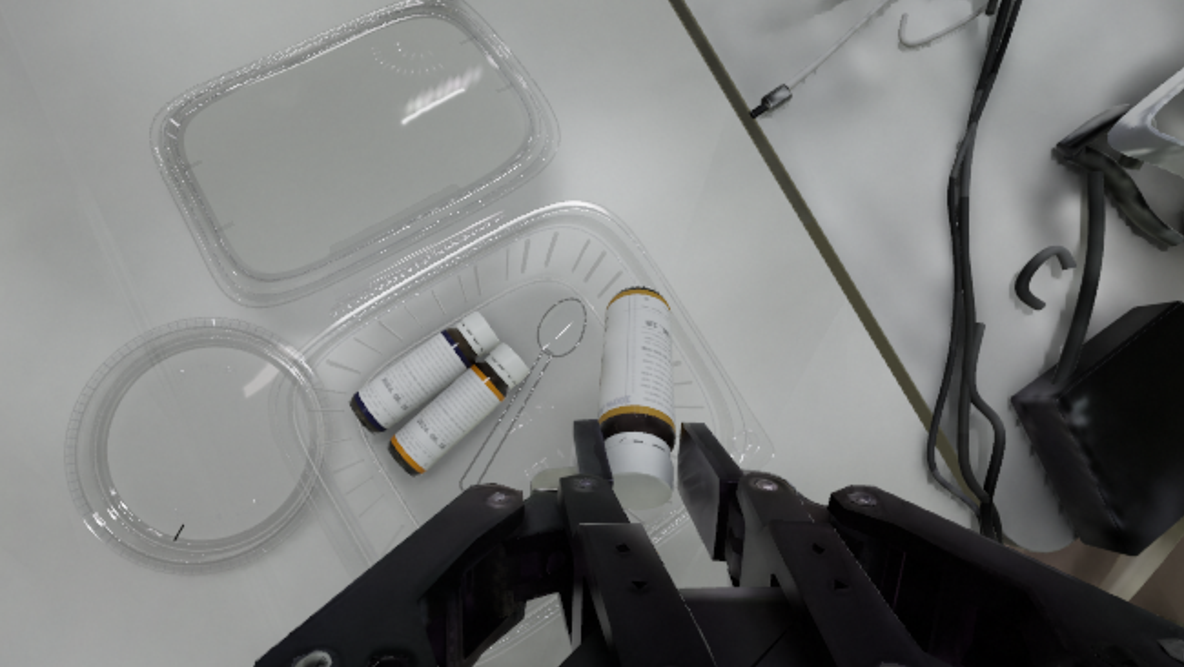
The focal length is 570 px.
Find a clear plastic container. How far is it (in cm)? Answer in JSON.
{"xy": [274, 219], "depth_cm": 27.7}
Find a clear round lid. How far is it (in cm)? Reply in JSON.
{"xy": [201, 478], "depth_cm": 28.3}
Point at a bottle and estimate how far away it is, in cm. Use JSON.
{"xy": [432, 425], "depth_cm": 27.8}
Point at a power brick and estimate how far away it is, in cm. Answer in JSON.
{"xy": [1124, 434], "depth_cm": 31.8}
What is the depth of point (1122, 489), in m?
0.31
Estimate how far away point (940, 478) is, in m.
0.33
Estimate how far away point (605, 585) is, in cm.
8.3
